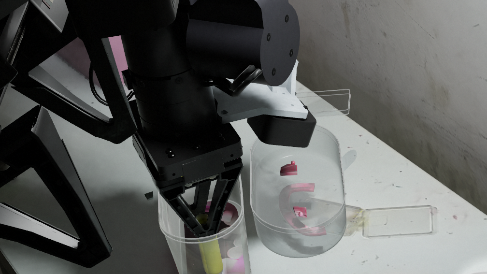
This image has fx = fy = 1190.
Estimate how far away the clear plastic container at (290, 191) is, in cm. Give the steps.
Real span ≈ 8.1 cm
Edge pixels: (249, 191), (345, 191)
Span in pixels = 345 − 249 = 96 px
Depth = focal length × real span / span in pixels = 1190 × 8.1 / 96 = 100.4 cm
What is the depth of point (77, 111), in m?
0.596
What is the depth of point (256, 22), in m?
0.782
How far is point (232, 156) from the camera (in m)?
0.872
